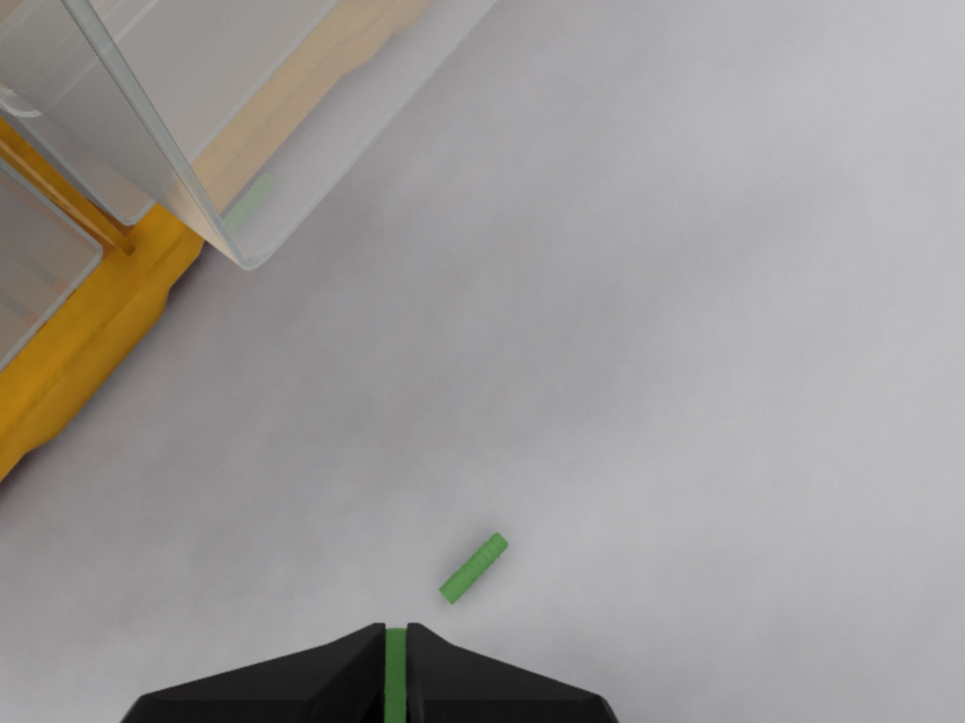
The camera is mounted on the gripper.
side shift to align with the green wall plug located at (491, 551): right by 2.6 cm
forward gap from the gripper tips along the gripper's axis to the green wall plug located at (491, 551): 5.8 cm
